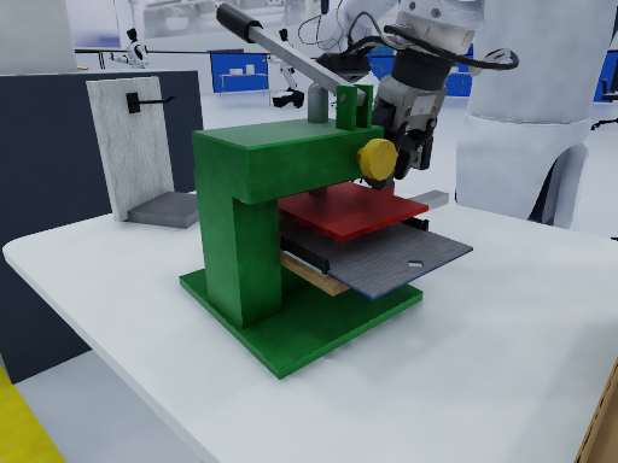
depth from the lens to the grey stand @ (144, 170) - 68.3cm
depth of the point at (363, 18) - 99.1cm
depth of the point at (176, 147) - 145.5cm
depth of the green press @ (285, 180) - 32.6cm
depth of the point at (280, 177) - 32.2cm
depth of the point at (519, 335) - 39.1cm
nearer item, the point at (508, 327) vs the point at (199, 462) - the point at (508, 327)
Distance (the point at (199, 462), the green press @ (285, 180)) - 95.9cm
